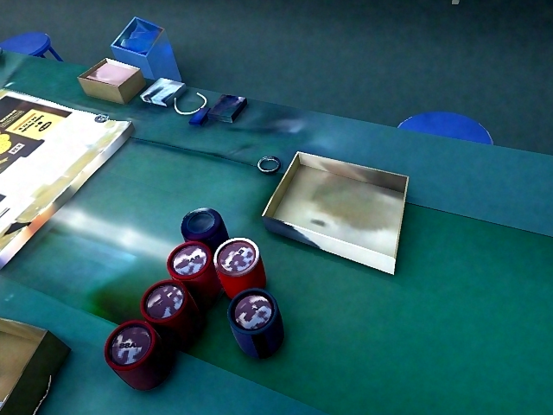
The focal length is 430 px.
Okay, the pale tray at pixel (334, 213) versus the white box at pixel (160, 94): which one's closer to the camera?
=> The closer one is the pale tray.
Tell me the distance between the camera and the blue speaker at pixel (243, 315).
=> The camera is 630 mm from the blue speaker at pixel (243, 315).
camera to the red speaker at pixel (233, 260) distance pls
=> Roughly 696 mm from the viewpoint.
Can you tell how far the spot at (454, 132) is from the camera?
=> The camera is 1400 mm from the spot at (454, 132).
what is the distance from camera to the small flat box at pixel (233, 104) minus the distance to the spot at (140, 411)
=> It's 457 mm farther away.
